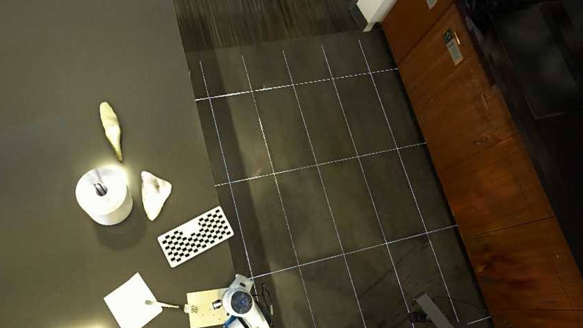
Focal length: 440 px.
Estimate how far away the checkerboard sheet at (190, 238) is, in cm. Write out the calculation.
Actual size ≈ 27.4 cm
Opposite edges: (164, 253), (227, 220)
Size in pixels = √((227 - 164)² + (253 - 220)²) = 71 px
Depth = focal length × actual size / size in pixels = 440 × 27.4 / 71 = 169.8 cm
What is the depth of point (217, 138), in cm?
285.7
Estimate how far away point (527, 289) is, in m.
2.38
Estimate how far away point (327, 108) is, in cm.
306.2
